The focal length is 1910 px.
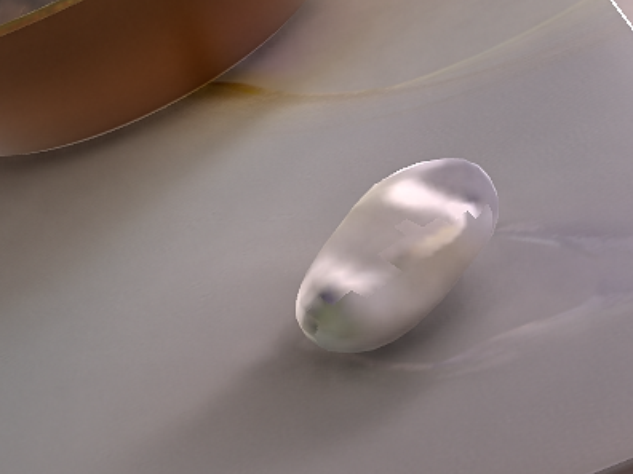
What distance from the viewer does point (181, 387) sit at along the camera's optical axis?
645 mm

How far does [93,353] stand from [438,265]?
154mm

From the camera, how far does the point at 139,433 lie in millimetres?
630

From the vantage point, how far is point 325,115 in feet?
2.584

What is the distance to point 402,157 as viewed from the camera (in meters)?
0.726

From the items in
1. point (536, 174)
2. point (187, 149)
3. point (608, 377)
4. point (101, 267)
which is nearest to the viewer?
point (608, 377)

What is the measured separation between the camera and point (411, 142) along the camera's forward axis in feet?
2.405

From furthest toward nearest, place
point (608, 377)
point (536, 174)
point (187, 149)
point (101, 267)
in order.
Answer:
1. point (187, 149)
2. point (101, 267)
3. point (536, 174)
4. point (608, 377)

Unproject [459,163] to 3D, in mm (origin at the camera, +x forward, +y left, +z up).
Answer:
(618, -46, 24)

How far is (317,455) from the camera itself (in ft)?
1.892

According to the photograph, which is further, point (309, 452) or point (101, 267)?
point (101, 267)

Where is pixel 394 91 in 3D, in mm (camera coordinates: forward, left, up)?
(780, -31, 59)

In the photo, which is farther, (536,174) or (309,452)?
(536,174)

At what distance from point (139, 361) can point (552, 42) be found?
0.702ft

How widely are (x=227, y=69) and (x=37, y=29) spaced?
0.363 feet

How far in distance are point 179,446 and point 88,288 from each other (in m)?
0.143

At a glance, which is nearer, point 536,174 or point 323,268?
point 323,268

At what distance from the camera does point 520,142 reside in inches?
27.42

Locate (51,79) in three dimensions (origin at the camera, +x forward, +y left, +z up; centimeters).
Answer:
(82.3, 11.4, 6.8)

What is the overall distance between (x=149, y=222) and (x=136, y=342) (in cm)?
9.4

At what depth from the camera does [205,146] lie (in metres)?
0.812

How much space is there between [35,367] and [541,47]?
9.24 inches

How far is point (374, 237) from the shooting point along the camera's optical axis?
1.988 ft
